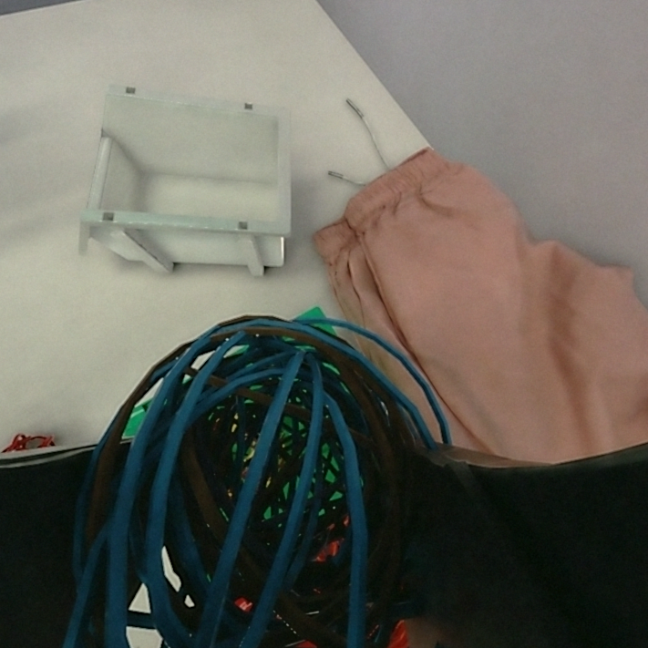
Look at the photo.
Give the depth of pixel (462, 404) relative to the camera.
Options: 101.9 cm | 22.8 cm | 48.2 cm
22.8 cm
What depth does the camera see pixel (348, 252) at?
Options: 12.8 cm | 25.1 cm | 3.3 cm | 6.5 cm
25.1 cm
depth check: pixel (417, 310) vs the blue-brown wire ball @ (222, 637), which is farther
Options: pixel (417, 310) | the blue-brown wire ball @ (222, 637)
pixel (417, 310)
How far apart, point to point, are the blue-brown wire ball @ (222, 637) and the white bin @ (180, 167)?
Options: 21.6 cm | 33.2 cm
33.2 cm
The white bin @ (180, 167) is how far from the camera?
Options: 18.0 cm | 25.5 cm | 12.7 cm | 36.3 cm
25.5 cm
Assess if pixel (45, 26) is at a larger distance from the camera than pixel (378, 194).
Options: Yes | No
Yes
